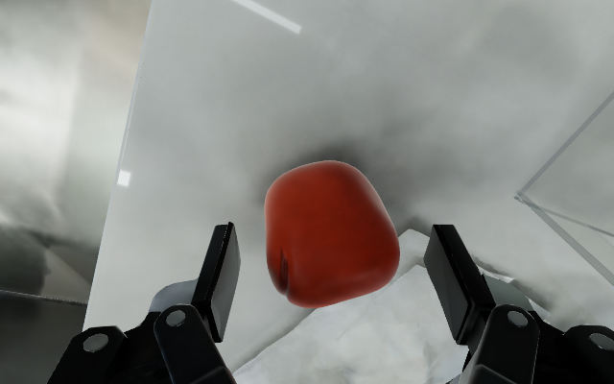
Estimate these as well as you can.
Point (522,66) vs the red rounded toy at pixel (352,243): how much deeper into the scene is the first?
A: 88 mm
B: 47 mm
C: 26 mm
C: 26 mm

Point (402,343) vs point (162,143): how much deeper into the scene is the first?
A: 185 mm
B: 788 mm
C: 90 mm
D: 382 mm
C: 90 mm

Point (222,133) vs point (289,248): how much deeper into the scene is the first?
22 mm

